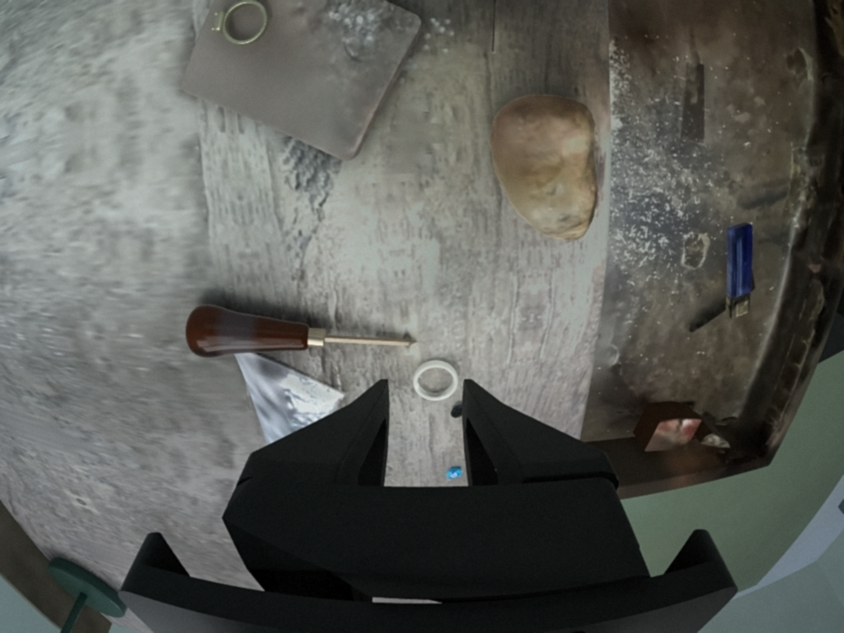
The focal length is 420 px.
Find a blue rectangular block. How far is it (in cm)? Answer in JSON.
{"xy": [737, 261], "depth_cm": 27.0}
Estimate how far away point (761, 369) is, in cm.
32.7
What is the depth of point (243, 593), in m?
0.05
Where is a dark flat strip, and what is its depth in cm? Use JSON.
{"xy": [694, 132], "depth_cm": 23.9}
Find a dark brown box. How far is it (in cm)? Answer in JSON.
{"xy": [682, 423], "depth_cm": 31.4}
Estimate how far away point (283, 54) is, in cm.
12.6
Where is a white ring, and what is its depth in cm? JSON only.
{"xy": [419, 391], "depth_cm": 20.0}
